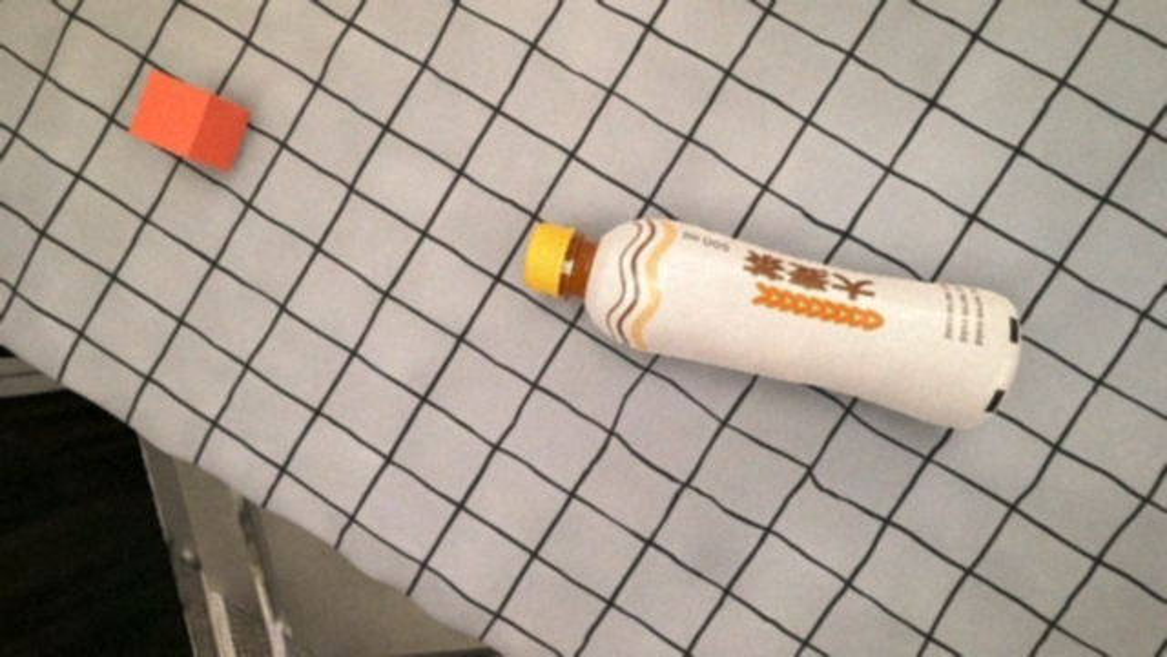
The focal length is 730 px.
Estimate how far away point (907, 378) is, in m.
0.314
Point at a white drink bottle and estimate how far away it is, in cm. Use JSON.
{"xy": [653, 283], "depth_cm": 31.9}
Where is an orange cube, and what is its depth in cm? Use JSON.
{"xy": [194, 130], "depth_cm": 37.2}
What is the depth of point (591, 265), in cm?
33.7
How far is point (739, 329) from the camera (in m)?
0.320
